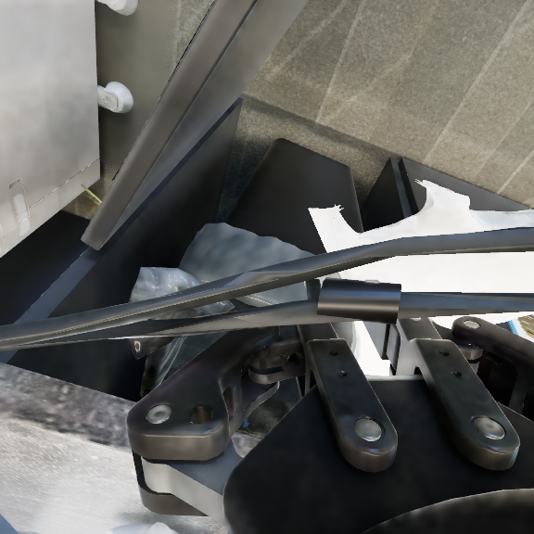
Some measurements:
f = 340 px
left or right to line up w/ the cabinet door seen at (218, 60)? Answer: Left.
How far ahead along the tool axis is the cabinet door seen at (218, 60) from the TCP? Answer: 0.111 meters.
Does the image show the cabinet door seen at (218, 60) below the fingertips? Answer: No.
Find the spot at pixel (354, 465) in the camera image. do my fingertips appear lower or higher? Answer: Higher.
